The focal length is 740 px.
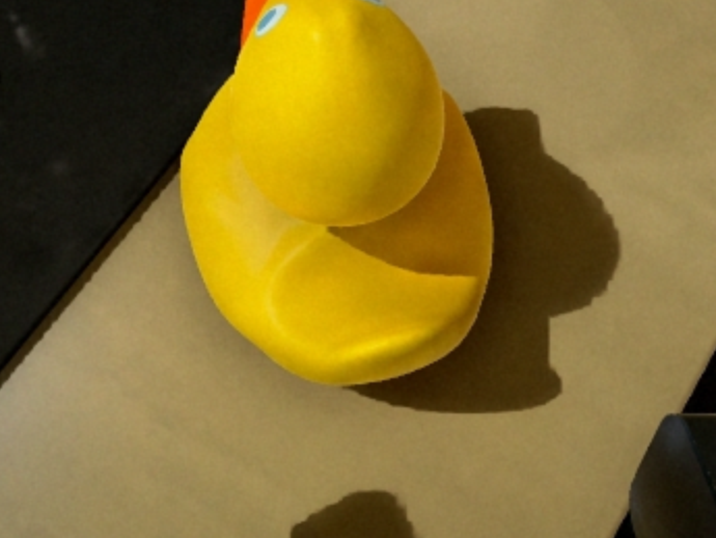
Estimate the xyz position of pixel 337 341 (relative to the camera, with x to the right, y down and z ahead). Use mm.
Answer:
(-4, 12, 128)

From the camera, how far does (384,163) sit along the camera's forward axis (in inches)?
4.19

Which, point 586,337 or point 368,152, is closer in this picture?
point 368,152

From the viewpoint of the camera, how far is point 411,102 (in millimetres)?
106

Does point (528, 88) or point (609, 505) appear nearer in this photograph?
point (609, 505)

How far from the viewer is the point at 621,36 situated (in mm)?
178

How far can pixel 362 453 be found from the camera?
0.503 feet

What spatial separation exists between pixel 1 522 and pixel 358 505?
7.2cm

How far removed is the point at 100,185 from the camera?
163mm

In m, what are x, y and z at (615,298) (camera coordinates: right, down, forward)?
(0.056, 0.006, 0.162)

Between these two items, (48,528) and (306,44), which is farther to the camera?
(48,528)

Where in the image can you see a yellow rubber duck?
(277, 202)

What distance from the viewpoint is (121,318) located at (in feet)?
0.52

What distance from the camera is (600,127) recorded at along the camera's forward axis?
172mm

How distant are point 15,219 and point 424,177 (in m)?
0.10

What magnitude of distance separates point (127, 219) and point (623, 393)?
0.11 m

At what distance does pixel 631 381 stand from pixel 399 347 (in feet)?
0.21

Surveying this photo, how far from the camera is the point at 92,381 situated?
156mm
